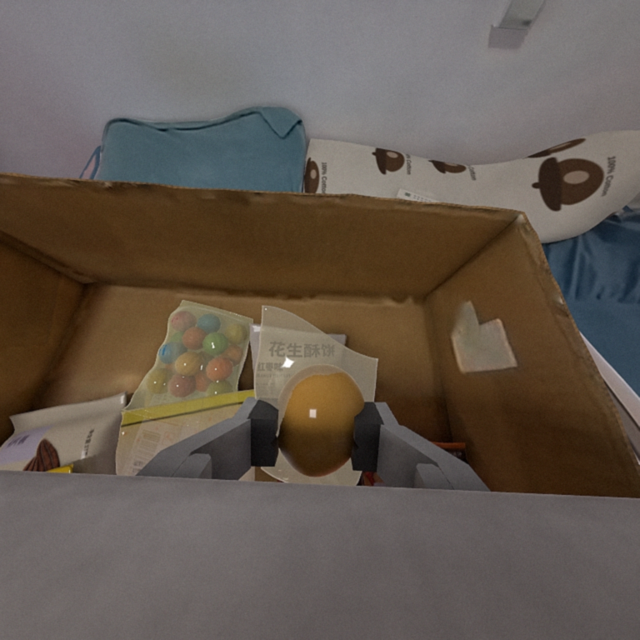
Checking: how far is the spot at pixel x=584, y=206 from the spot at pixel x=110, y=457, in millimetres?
Approximately 1129 mm.
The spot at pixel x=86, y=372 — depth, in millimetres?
It's 173 mm away.
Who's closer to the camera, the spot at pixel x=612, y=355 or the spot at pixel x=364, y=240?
The spot at pixel x=364, y=240 is in front.
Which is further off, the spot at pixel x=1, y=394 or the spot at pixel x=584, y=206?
I think the spot at pixel x=584, y=206.
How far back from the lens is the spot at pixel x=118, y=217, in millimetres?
The spot at pixel x=118, y=217 sits about 129 mm away.
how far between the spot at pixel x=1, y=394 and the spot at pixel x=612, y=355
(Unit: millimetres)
About 1095 mm apart.
